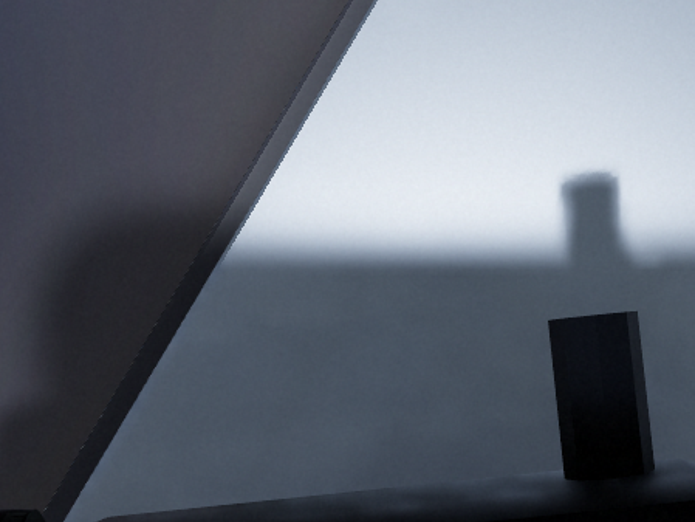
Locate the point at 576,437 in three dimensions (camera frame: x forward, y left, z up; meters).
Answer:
(0.125, -0.020, -0.015)

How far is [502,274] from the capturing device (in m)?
0.19

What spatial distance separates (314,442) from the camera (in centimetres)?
19.7

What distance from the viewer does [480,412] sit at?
7.66 inches

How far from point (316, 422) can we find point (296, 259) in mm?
22

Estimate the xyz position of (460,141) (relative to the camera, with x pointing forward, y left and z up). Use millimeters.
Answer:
(194, -15, 16)

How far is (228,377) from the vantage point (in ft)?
0.65

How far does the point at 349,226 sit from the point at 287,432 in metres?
0.03

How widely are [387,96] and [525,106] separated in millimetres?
19

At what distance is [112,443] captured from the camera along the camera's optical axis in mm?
200

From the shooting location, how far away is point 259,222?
0.648 feet

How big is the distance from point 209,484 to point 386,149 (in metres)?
0.05

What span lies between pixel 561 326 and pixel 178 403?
0.09m

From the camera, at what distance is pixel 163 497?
19.9 cm

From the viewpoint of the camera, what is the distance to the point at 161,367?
19.9 centimetres

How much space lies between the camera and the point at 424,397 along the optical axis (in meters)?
0.20

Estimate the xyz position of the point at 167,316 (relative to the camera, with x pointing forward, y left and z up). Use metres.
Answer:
(0.205, 0.024, -0.008)
